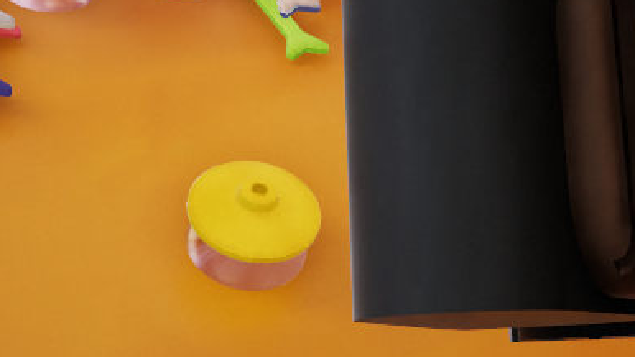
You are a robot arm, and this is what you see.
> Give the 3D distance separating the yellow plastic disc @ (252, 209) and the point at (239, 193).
0.4 cm
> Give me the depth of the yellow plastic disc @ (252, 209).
16.8 cm
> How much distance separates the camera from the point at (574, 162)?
4.5 cm
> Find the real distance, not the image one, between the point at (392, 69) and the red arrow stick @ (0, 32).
17.8 cm
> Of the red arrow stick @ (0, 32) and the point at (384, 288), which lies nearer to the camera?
the point at (384, 288)
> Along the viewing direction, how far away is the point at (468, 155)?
4.3 cm
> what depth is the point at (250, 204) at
16.7 cm
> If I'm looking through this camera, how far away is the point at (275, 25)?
23.2 cm
